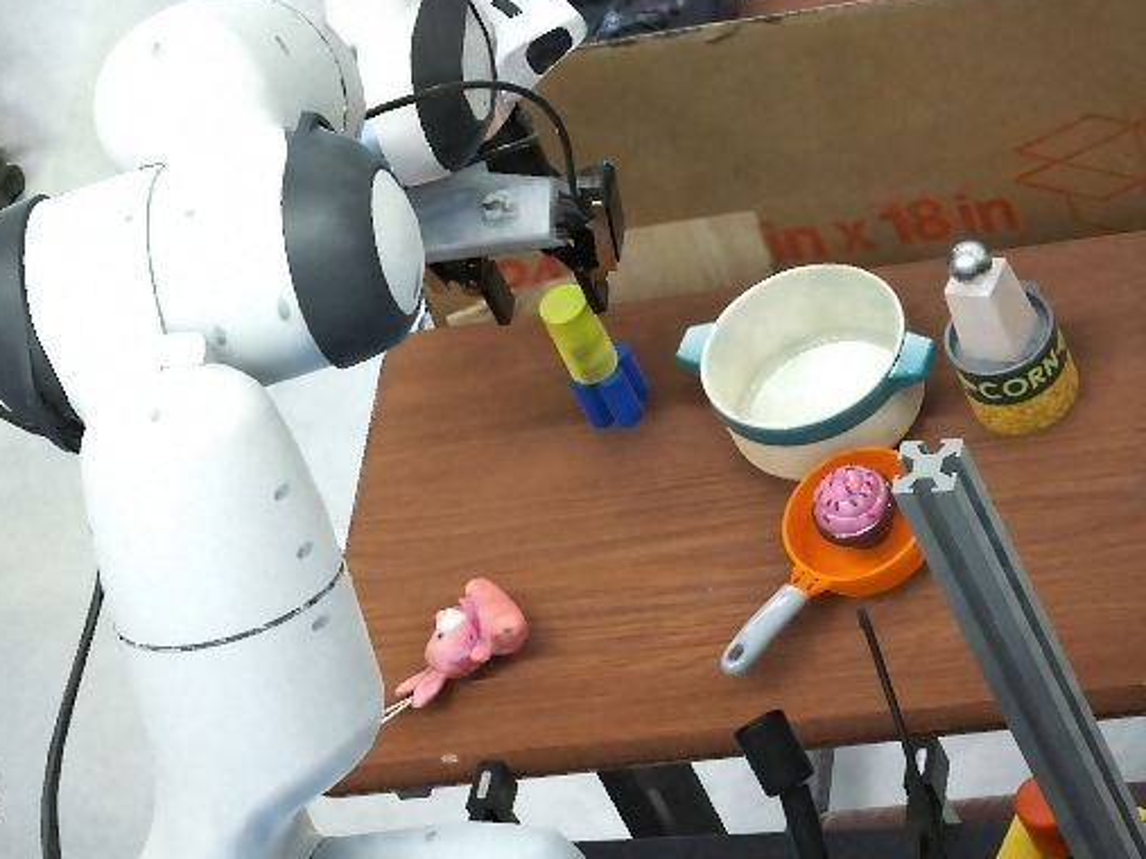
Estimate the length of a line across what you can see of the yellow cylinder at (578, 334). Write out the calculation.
Physical size ~ 6.4 cm
Edge pixels: (555, 287), (601, 379)
Apparent size = sqrt((601 - 555)**2 + (379 - 287)**2) = 103 px
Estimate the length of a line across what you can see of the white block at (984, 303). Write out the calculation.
Physical size ~ 4.4 cm
Edge pixels: (952, 313), (1023, 291)
Apparent size = sqrt((1023 - 952)**2 + (313 - 291)**2) = 74 px
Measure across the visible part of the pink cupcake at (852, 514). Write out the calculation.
Physical size ~ 4.7 cm
Edge pixels: (848, 546), (860, 465)
Apparent size = sqrt((860 - 848)**2 + (546 - 465)**2) = 82 px
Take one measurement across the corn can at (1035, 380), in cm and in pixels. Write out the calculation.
Physical size ~ 6.3 cm
Edge pixels: (972, 408), (1073, 365)
Apparent size = sqrt((1073 - 972)**2 + (408 - 365)**2) = 110 px
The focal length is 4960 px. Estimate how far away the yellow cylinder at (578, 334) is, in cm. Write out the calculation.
Depth = focal length * physical size / apparent size = 4960 * 6.4 / 103 = 308.2 cm
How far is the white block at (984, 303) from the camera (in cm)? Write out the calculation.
Depth = focal length * physical size / apparent size = 4960 * 4.4 / 74 = 294.9 cm
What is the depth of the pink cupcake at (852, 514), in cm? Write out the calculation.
Depth = focal length * physical size / apparent size = 4960 * 4.7 / 82 = 284.3 cm
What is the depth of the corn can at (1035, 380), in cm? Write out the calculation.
Depth = focal length * physical size / apparent size = 4960 * 6.3 / 110 = 284.1 cm
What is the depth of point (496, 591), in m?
2.906
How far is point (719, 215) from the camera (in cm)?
304.3
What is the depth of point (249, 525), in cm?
221.9
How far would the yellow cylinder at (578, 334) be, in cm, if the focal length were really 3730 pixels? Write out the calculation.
Depth = focal length * physical size / apparent size = 3730 * 6.4 / 103 = 231.8 cm
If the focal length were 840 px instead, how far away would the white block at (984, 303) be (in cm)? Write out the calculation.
Depth = focal length * physical size / apparent size = 840 * 4.4 / 74 = 49.9 cm
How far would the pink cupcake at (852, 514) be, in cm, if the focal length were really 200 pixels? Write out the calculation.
Depth = focal length * physical size / apparent size = 200 * 4.7 / 82 = 11.5 cm
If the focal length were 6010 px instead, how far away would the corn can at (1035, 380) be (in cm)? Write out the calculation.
Depth = focal length * physical size / apparent size = 6010 * 6.3 / 110 = 344.2 cm
